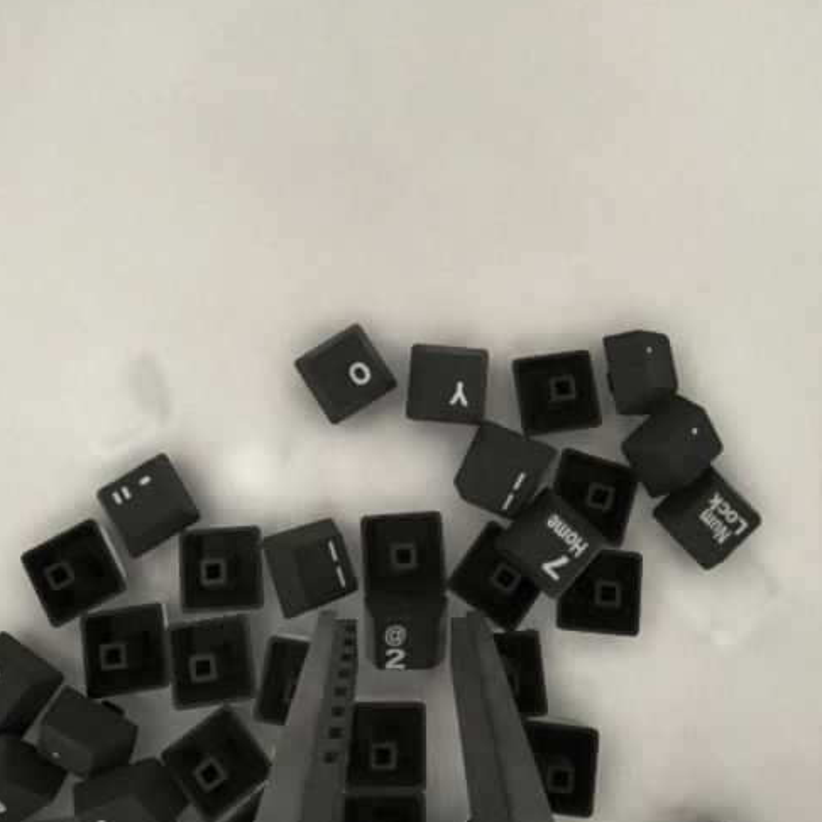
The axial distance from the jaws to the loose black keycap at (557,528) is 0.01 m.
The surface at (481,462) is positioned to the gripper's right.
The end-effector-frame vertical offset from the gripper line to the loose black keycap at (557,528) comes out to 0.02 m up.
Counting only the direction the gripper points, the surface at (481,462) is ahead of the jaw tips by 0.02 m.
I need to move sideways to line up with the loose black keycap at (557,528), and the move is 0.03 m right.
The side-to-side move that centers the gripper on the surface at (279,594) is 0.03 m left.
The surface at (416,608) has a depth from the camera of 0.11 m.
